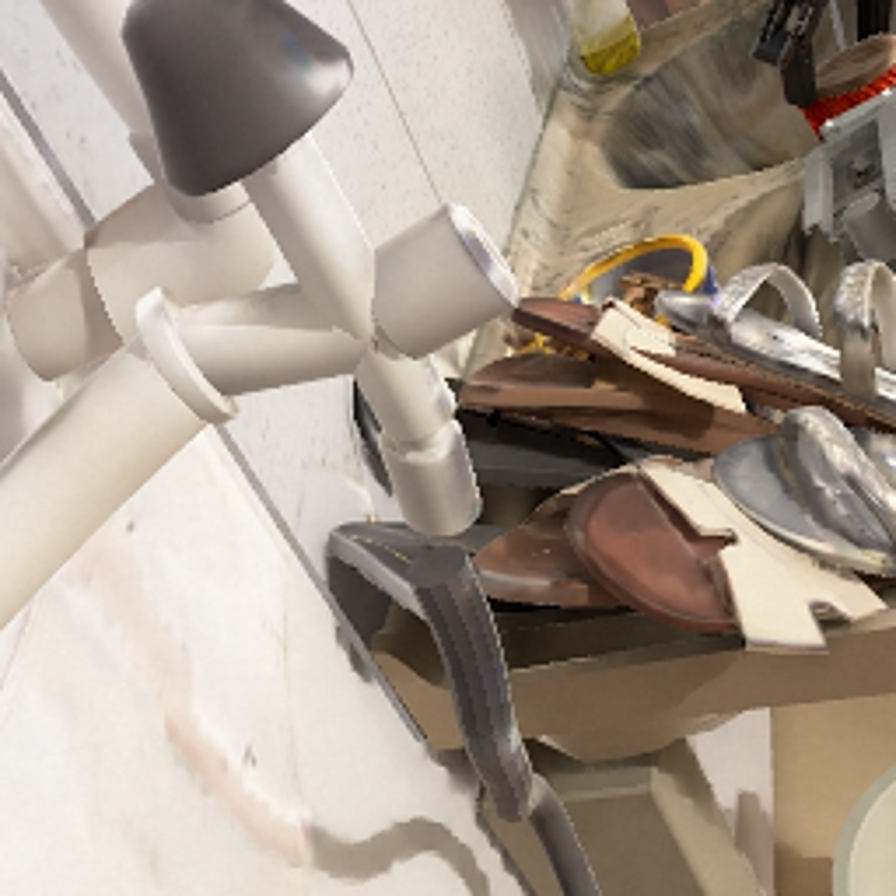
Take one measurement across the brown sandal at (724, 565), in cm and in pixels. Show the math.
True size ≈ 11.7 cm
Opposite edges: (588, 483), (818, 622)
Size in pixels = sqrt((818 - 588)^2 + (622 - 483)^2) = 269 px
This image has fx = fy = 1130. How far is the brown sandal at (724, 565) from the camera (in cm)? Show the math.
Depth = focal length * true size / size in pixels = 1130 * 11.7 / 269 = 49.1 cm
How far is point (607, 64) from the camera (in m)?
1.207
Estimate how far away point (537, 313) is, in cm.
61.0
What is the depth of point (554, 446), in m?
0.658
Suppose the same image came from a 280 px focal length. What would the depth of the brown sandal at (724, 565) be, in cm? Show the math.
Depth = focal length * true size / size in pixels = 280 * 11.7 / 269 = 12.2 cm
